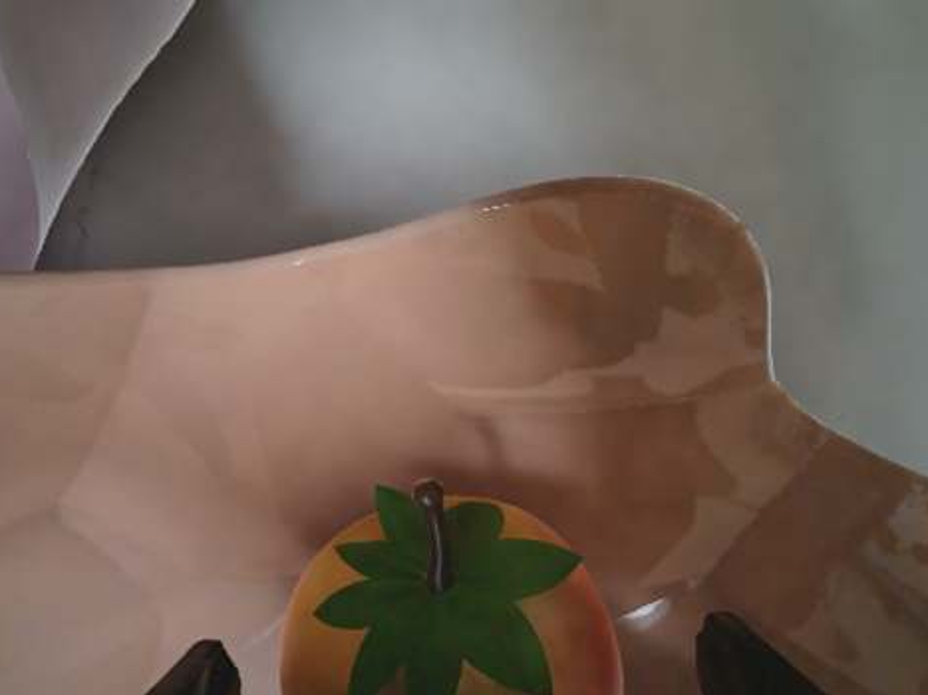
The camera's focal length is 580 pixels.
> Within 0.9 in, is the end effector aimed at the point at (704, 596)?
no
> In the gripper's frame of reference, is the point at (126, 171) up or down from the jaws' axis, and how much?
up 2.8 in
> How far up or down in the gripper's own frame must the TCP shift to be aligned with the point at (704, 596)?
down 0.7 in
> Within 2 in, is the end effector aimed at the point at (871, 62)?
no
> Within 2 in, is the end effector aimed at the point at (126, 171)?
no
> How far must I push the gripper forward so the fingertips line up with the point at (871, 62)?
3.9 in
